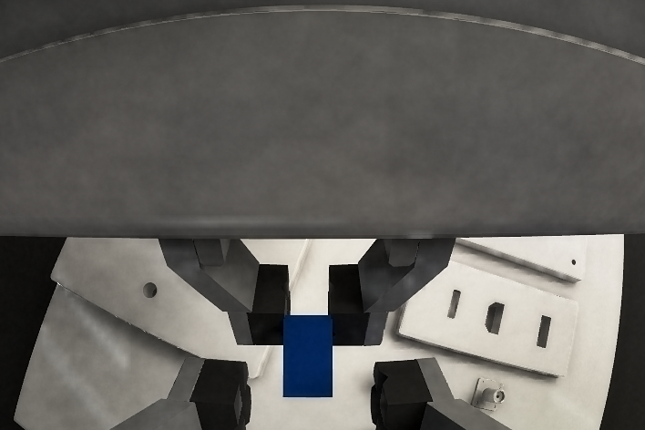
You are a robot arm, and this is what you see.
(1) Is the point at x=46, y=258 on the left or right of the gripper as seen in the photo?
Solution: left
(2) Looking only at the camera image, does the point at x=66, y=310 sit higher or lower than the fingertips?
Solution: higher
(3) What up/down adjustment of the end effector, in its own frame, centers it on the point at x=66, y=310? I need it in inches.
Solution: down by 2.1
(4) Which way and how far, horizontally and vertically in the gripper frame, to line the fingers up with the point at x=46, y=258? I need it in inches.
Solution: left by 7.7 / down by 1.1
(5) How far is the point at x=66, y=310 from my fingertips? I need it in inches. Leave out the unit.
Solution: 7.9
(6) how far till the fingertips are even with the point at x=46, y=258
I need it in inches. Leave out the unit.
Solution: 5.3
